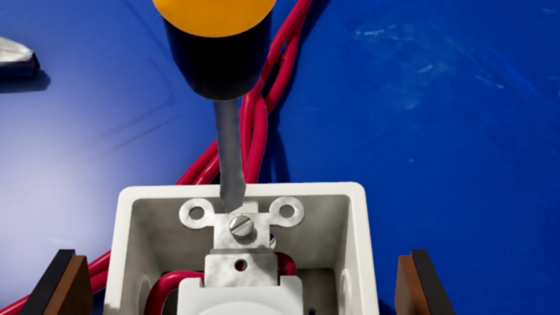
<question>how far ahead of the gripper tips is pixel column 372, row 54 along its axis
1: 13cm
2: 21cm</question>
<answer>1</answer>
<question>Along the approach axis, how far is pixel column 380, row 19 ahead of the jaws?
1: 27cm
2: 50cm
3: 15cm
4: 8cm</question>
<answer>3</answer>
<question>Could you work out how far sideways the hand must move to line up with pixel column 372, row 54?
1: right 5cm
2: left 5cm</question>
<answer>1</answer>
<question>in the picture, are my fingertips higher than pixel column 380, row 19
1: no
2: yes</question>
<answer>1</answer>
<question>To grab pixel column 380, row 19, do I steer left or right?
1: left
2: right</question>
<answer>2</answer>
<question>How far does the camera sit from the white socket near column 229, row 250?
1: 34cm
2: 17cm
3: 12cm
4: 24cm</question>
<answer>2</answer>
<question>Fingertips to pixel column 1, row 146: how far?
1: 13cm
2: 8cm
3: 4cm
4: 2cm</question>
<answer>1</answer>
